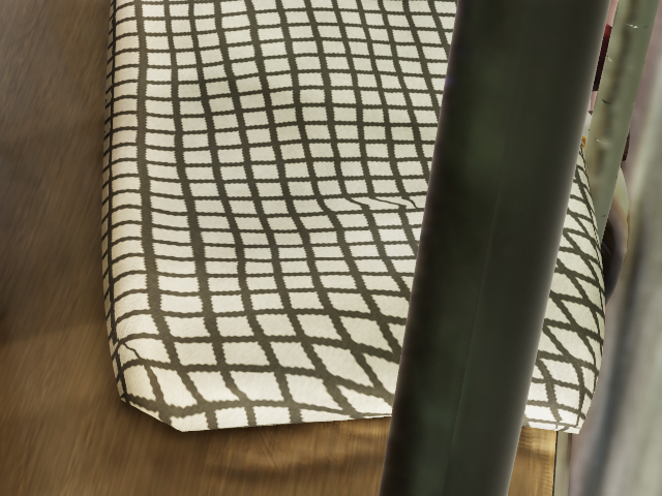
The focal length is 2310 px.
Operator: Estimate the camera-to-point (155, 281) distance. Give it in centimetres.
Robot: 68.6 cm
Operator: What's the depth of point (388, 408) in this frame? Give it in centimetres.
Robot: 66.8 cm
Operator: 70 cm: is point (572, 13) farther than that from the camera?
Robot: nope
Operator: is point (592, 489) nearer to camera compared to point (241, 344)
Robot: nope
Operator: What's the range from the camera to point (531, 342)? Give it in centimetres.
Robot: 49.1 cm
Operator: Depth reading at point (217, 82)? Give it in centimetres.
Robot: 78.5 cm
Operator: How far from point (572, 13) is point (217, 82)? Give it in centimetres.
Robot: 36.1 cm
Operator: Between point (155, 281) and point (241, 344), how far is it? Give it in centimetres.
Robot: 3.7 cm
